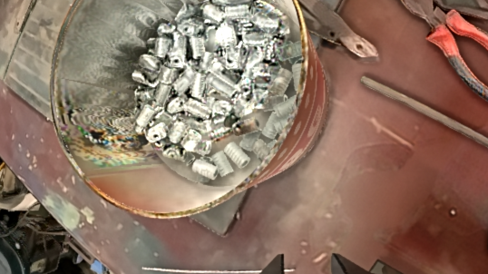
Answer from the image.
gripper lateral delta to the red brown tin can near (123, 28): 5 inches left.
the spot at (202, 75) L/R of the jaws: Left.
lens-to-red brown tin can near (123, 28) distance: 9 inches.
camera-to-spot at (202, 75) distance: 9 inches.
